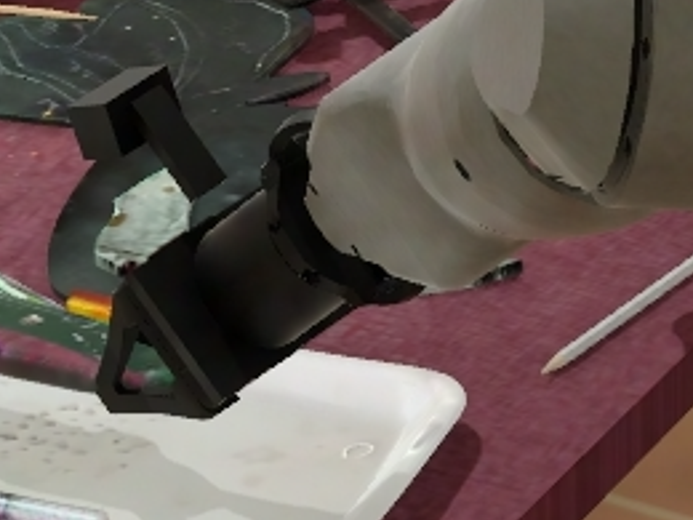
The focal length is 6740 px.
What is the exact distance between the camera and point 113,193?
3.10m

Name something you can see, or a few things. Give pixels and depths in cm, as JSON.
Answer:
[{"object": "white pencil", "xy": [601, 332], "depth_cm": 298.1}]

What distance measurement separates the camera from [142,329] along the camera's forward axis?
279.0cm

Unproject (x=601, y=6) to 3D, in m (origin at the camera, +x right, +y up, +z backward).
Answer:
(0.084, 0.084, -2.233)

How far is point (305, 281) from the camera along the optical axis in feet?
8.97

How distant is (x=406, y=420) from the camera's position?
114.54 inches

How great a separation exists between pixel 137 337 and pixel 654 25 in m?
0.64

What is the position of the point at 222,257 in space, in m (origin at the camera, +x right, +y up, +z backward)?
(-0.051, 0.001, -2.761)

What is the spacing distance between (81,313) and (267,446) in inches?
3.90

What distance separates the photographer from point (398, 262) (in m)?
2.63

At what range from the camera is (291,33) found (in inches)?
127.70

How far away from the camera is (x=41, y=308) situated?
9.502 ft

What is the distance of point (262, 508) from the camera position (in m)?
2.86

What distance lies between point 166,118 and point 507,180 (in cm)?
40.4
